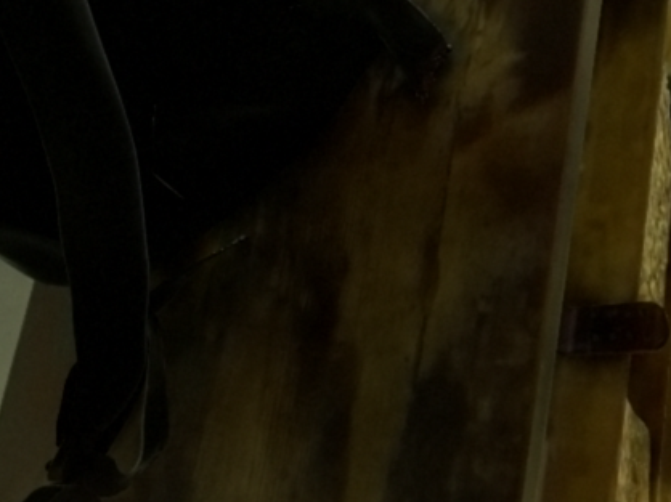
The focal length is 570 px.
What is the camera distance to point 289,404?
0.838ft

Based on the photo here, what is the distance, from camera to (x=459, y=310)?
0.734 ft

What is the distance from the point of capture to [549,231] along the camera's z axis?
0.704 feet

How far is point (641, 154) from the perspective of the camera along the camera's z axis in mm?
529

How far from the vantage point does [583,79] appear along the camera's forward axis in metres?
0.24

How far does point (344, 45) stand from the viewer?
291 mm

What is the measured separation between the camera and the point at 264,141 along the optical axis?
30.5 cm

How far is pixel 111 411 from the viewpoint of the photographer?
0.24 meters

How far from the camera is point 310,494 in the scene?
23.0cm
